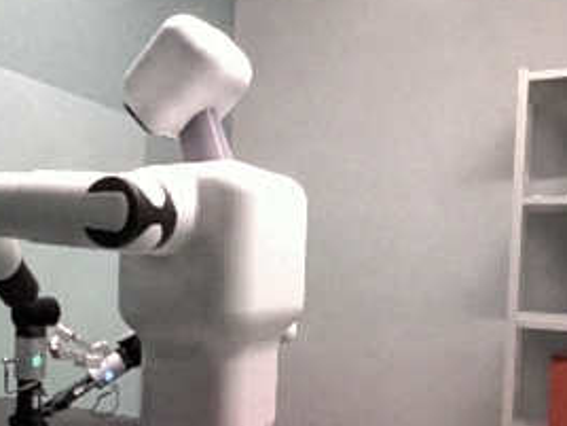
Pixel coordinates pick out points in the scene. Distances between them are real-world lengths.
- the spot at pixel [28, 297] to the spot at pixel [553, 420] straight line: 2.08 metres
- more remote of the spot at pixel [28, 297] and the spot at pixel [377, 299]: the spot at pixel [377, 299]
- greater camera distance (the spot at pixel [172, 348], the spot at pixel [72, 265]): the spot at pixel [72, 265]
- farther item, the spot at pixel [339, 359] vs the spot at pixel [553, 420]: the spot at pixel [339, 359]
